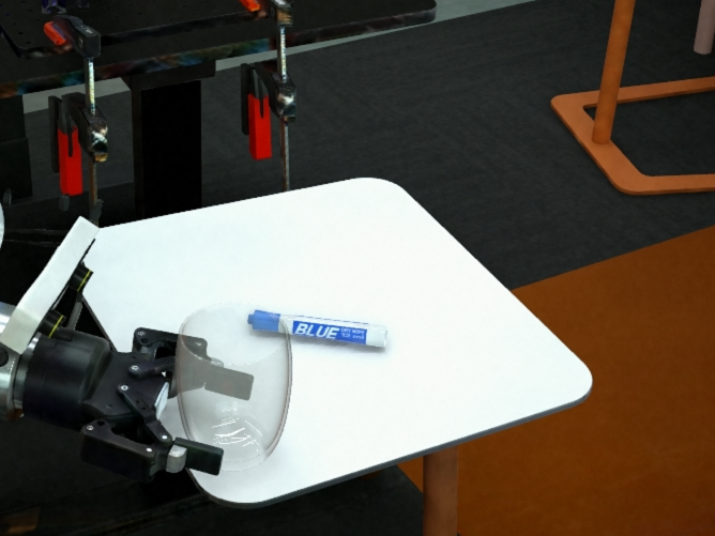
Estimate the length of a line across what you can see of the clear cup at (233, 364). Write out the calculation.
Physical size ≈ 12.8 cm
Opposite edges: (233, 301), (233, 471)
Size in pixels = 471 - 301 = 170 px
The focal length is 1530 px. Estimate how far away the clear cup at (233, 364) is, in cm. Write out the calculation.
Depth = focal length × physical size / size in pixels = 1530 × 12.8 / 170 = 115.2 cm
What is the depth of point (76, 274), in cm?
116.6
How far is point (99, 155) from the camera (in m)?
1.520
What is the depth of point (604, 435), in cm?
220.4
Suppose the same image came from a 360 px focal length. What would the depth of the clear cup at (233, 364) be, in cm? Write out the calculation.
Depth = focal length × physical size / size in pixels = 360 × 12.8 / 170 = 27.1 cm
